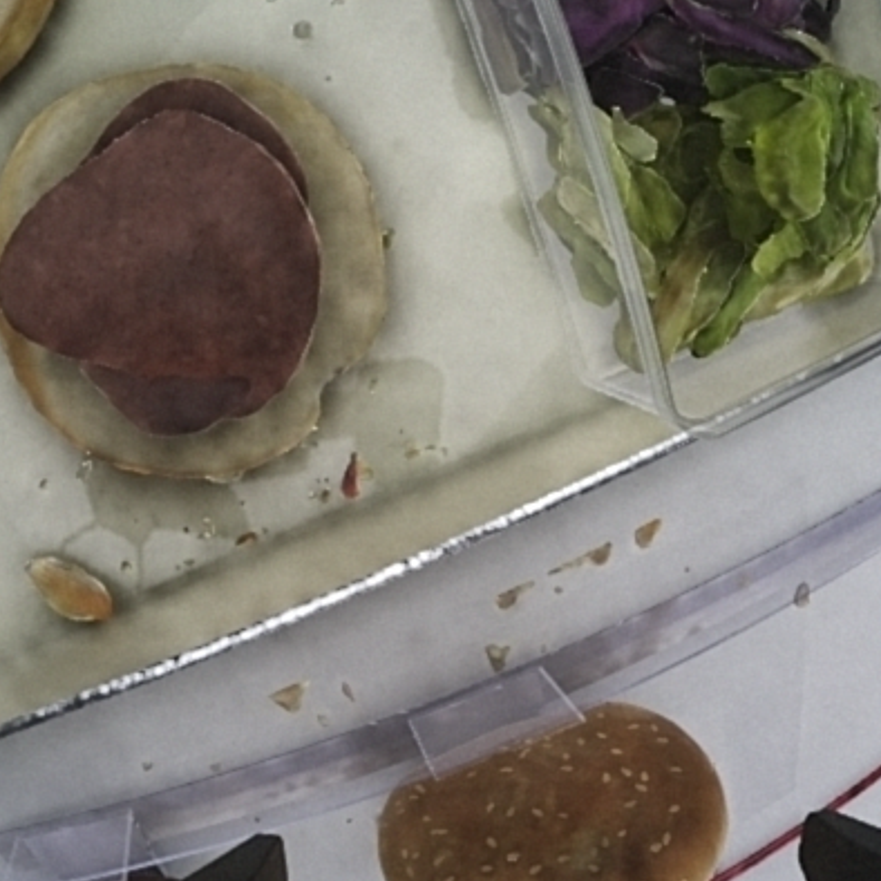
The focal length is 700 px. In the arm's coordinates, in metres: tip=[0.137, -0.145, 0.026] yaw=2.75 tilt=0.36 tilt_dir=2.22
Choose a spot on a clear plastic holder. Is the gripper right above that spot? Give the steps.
Clear plastic holder: pixel (700, 609)
Where the gripper would land: (405, 611)
Gap right in the picture ~ 0.089 m
Gap up in the picture ~ -0.009 m
Picture right, in the arm's axes = (cos(yaw), sin(yaw)) = (cos(2.75), sin(2.75)) = (-0.924, 0.382)
Picture up, in the arm's axes = (-sin(yaw), cos(yaw)) = (-0.382, -0.924)
Move = gap right * picture right + gap up * picture up = 0.089 * (-0.924, 0.382) + (-0.009) * (-0.382, -0.924) = (-0.079, 0.042) m
Goal = tip + move = (0.137, -0.145) + (-0.079, 0.042) = (0.058, -0.103) m
Length of the move = sqrt((-0.079)**2 + 0.042**2) = 0.089 m
Lined up (within 0.02 m)? 0.089 >= 0.02, so no
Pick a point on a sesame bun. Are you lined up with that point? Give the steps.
Sesame bun: pixel (513, 875)
Where the gripper would land: (405, 611)
Gap right in the picture ~ 0.004 m
Gap up in the picture ~ -0.032 m
Picture right, in the arm's axes = (cos(yaw), sin(yaw)) = (cos(2.75), sin(2.75)) = (-0.924, 0.382)
Picture up, in the arm's axes = (-sin(yaw), cos(yaw)) = (-0.382, -0.924)
Move = gap right * picture right + gap up * picture up = 0.004 * (-0.924, 0.382) + (-0.032) * (-0.382, -0.924) = (0.009, 0.031) m
Goal = tip + move = (0.137, -0.145) + (0.009, 0.031) = (0.146, -0.114) m
Length of the move = sqrt(0.009**2 + 0.031**2) = 0.032 m
Lined up (within 0.02 m)? 0.032 >= 0.02, so no
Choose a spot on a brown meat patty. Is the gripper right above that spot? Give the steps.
Brown meat patty: pixel (153, 298)
Where the gripper would land: (405, 611)
Gap right in the picture ~ -0.056 m
Gap up in the picture ~ 0.086 m
Picture right, in the arm's axes = (cos(yaw), sin(yaw)) = (cos(2.75), sin(2.75)) = (-0.924, 0.382)
Picture up, in the arm's axes = (-sin(yaw), cos(yaw)) = (-0.382, -0.924)
Move = gap right * picture right + gap up * picture up = -0.056 * (-0.924, 0.382) + 0.086 * (-0.382, -0.924) = (0.019, -0.101) m
Goal = tip + move = (0.137, -0.145) + (0.019, -0.101) = (0.156, -0.246) m
Length of the move = sqrt(0.019**2 + (-0.101)**2) = 0.103 m
Lined up (within 0.02 m)? 0.103 >= 0.02, so no
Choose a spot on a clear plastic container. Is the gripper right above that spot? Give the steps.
Clear plastic container: pixel (571, 193)
Where the gripper would land: (405, 611)
Gap right in the picture ~ 0.029 m
Gap up in the picture ~ 0.107 m
Picture right, in the arm's axes = (cos(yaw), sin(yaw)) = (cos(2.75), sin(2.75)) = (-0.924, 0.382)
Picture up, in the arm's axes = (-sin(yaw), cos(yaw)) = (-0.382, -0.924)
Move = gap right * picture right + gap up * picture up = 0.029 * (-0.924, 0.382) + 0.107 * (-0.382, -0.924) = (-0.068, -0.088) m
Goal = tip + move = (0.137, -0.145) + (-0.068, -0.088) = (0.069, -0.233) m
Length of the move = sqrt((-0.068)**2 + (-0.088)**2) = 0.111 m
Lined up (within 0.02 m)? 0.111 >= 0.02, so no
